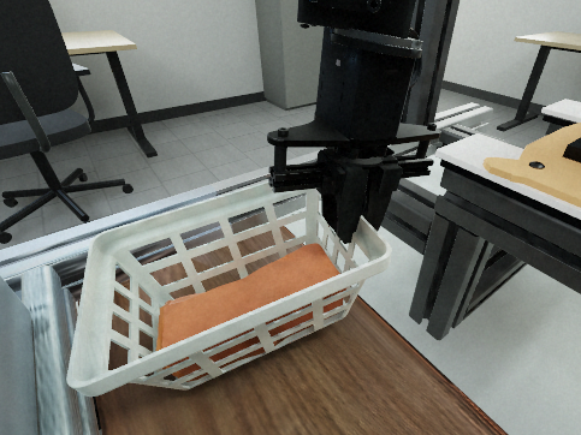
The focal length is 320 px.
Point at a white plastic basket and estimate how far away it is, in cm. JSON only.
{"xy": [98, 273], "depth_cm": 17.7}
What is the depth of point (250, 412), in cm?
17.9
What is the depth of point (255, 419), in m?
0.177
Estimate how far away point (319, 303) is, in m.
0.171
